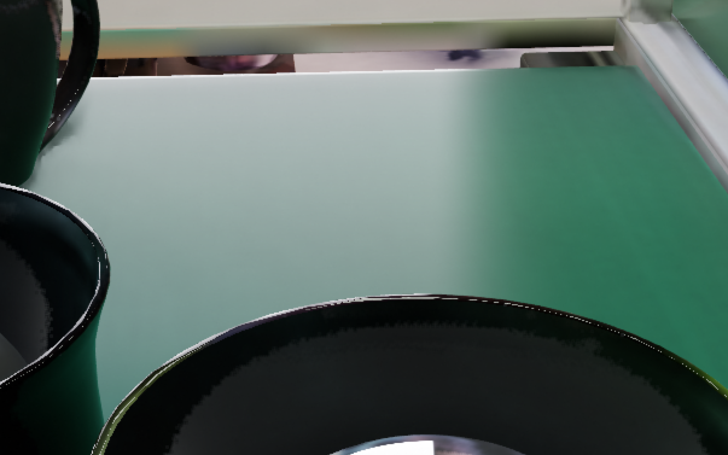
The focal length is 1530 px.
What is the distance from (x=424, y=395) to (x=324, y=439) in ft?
0.081

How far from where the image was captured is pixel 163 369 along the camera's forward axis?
1.022ft

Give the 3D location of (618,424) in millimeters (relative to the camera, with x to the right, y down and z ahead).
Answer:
(55, 42, 327)

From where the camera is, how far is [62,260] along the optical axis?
1.230ft

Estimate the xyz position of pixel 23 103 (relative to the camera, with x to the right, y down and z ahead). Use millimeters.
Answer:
(-177, -65, 797)

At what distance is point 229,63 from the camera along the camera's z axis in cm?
158.8

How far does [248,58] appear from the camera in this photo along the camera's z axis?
5.213ft

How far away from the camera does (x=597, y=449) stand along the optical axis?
33.4 cm

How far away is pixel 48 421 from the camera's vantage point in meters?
0.324

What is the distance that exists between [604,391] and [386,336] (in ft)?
0.162

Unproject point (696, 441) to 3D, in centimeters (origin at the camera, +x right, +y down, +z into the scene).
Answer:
(6.8, 4.4, 31.0)

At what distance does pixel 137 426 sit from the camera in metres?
0.301

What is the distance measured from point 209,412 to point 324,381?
2.9cm

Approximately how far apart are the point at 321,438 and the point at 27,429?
0.217ft

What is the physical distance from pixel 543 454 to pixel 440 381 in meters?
0.029

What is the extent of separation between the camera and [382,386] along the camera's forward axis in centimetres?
34.2

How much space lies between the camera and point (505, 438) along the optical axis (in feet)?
1.133
